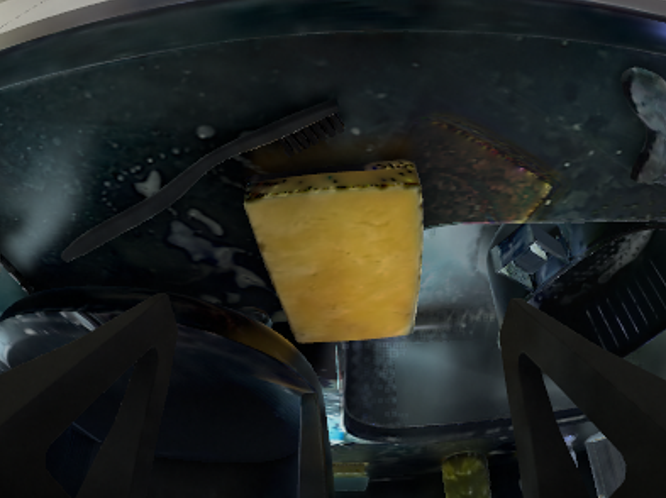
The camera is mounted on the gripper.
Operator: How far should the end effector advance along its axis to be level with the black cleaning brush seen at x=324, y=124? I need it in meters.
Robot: 0.09
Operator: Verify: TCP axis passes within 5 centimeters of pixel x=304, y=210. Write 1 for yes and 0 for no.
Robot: 1
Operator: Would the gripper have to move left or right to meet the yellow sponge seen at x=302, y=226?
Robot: left
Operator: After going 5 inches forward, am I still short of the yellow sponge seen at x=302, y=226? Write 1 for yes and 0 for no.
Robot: 0
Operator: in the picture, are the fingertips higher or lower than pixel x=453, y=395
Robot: higher
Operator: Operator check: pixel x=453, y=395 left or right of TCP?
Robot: right
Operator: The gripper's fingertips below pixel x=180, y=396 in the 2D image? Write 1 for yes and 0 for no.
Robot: 0
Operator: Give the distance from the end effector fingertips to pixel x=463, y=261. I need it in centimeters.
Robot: 38
